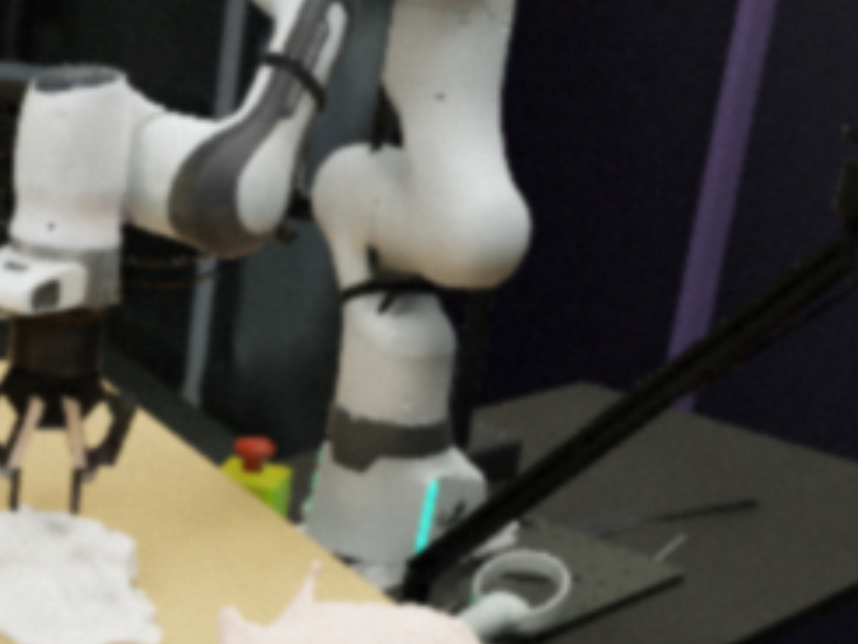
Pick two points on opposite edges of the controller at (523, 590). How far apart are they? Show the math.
Actual size: about 10.2 cm
Endpoints: (470, 605), (570, 578)
Size in pixels = sqrt((570 - 470)^2 + (605 - 578)^2) = 104 px
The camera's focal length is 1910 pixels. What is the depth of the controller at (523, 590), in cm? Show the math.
Depth = focal length * actual size / size in pixels = 1910 * 10.2 / 104 = 187.3 cm
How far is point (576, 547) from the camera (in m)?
2.074
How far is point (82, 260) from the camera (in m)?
1.480
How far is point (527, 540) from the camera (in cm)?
208.0
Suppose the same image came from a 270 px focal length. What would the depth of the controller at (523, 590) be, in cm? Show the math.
Depth = focal length * actual size / size in pixels = 270 * 10.2 / 104 = 26.5 cm
